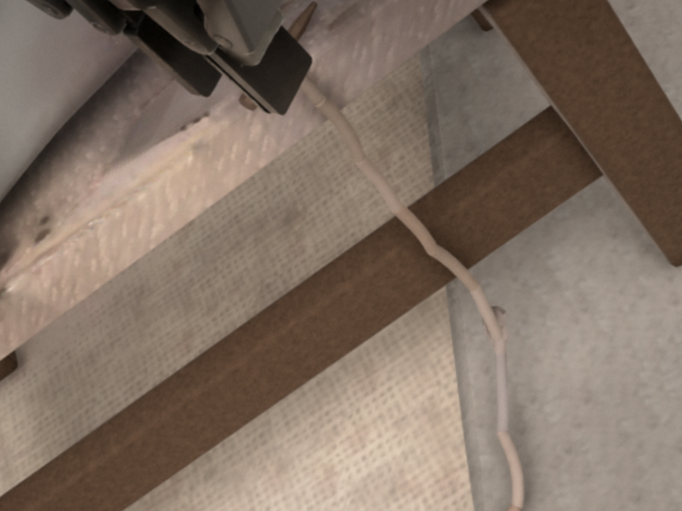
(1) Does the spot at 585,48 fall at a range of less than 200 millimetres from the camera?
A: No
B: Yes
Solution: A
(2) Does the spot at 77,495 fall at a range of less than 1000 millimetres from the camera?
A: Yes
B: No
Solution: A
(3) Does the spot at 210,435 fall at a range of less than 940 millimetres from the camera?
A: No
B: Yes
Solution: B
(4) Does the spot at 424,40 fall at a range of less than 400 millimetres from the camera?
A: No
B: Yes
Solution: A
(5) Does the spot at 317,53 fall at a range of less than 270 millimetres from the camera?
A: No
B: Yes
Solution: A
(6) Does the spot at 121,245 fall at a range of less than 200 millimetres from the camera?
A: No
B: Yes
Solution: A
(7) How far from the camera would you say the spot at 564,65 is?
A: 809 millimetres
B: 558 millimetres
C: 1173 millimetres
Solution: B
(8) Between the spot at 424,40 and the spot at 77,495, what's the distance?
A: 152 millimetres
B: 300 millimetres
C: 77 millimetres
D: 591 millimetres
Solution: B
